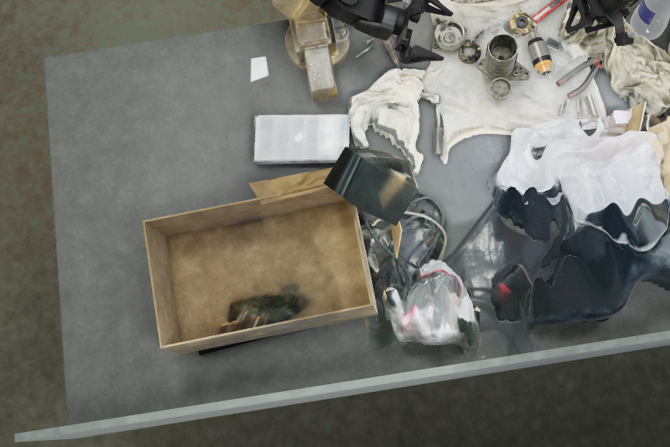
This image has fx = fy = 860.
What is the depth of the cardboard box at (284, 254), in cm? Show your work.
True span: about 44.4 cm
Endpoints: (151, 281), (362, 239)
Span in pixels = sqrt((362 - 151)^2 + (281 - 239)^2) = 215 px
Depth = focal length * true span / span in pixels = 860 * 44.4 / 215 = 177.6 cm
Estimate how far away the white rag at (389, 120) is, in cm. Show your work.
True span: about 15.2 cm
Endpoints: (350, 120), (418, 121)
Span in pixels = sqrt((418 - 350)^2 + (121 - 120)^2) = 68 px
Depth = focal length * true span / span in pixels = 860 * 15.2 / 68 = 192.2 cm
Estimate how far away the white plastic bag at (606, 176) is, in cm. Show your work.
True span: about 36.3 cm
Endpoints: (511, 140), (668, 200)
Span in pixels = sqrt((668 - 511)^2 + (200 - 140)^2) = 168 px
Depth = focal length * true span / span in pixels = 860 * 36.3 / 168 = 185.8 cm
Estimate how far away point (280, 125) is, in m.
1.925
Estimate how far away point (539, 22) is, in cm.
198.8
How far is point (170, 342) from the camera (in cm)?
173.3
